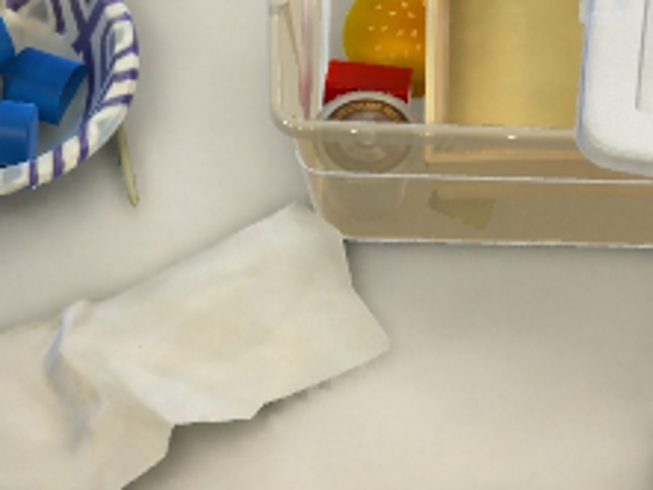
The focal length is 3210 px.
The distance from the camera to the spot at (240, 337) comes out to 1.46 m.
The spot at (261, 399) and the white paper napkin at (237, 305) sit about 0.05 m from each other.
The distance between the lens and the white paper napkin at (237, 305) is 1.47 m.
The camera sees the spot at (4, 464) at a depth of 1.41 m.
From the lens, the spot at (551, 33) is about 1.51 m away.
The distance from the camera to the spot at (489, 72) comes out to 1.50 m.
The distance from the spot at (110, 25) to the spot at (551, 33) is 0.21 m.
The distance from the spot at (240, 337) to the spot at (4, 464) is 0.13 m.
